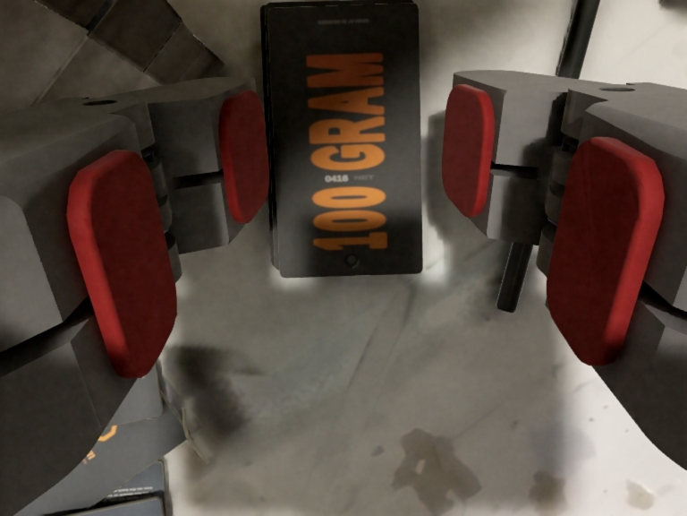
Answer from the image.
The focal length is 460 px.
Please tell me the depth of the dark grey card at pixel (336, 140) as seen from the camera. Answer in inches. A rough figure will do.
6
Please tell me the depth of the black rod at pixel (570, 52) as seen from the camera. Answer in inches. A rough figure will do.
7
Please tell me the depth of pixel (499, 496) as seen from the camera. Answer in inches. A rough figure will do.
8
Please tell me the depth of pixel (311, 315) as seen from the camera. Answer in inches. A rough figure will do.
7
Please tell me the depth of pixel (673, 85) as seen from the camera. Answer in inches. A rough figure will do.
7
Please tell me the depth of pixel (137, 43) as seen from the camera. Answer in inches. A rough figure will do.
5
